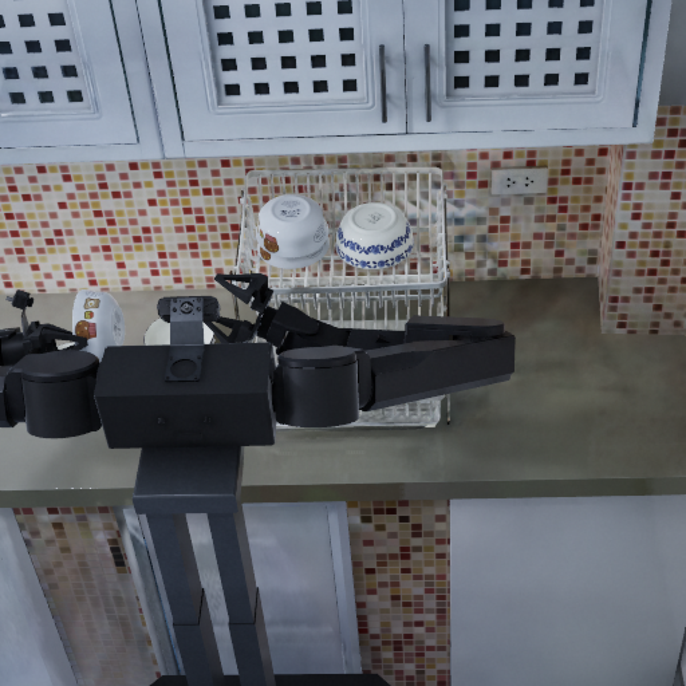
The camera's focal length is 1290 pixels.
Q1. How far does the white bowl located at (x=291, y=237) lie from the point of view of this shot? [m]
A1. 2.45 metres.

Q2. does the spot at (x=308, y=121) sit closer to the lens than the white power socket located at (x=516, y=184) does
Yes or no?
A2. Yes.

Q3. What's the range from the camera to the spot at (x=397, y=641)? [m]
A3. 2.97 metres.

Q4. is the spot at (x=152, y=385) behind the spot at (x=291, y=216) depth-wise
Yes or no?
A4. No.

Q5. How far does the spot at (x=511, y=110) lie from the point of view of this shot? [m]
A5. 2.27 metres.

